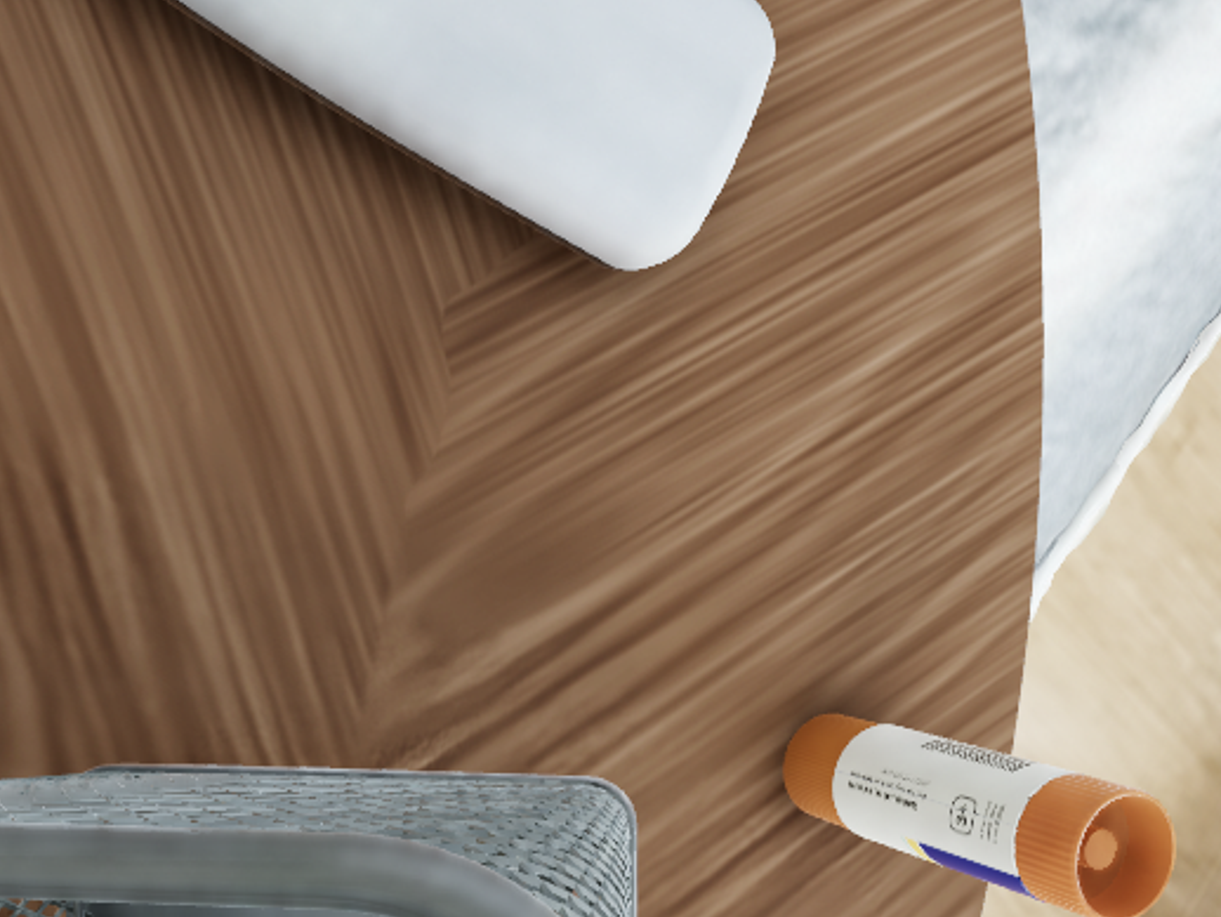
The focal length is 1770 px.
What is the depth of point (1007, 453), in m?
0.443
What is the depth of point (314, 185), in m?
0.353
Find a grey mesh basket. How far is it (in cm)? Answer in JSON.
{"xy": [482, 906], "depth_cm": 9.5}
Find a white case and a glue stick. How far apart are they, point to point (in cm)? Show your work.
White case: at (625, 48), depth ≈ 33.9 cm
Glue stick: at (1021, 849), depth ≈ 34.4 cm
Difference in the image plane ≈ 17.2 cm
Depth difference = 34.4 − 33.9 = 0.5 cm
Distance = √(difference in the image plane² + depth difference²) = √(17.2² + 0.5²) = 17.2 cm
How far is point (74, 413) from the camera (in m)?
0.337
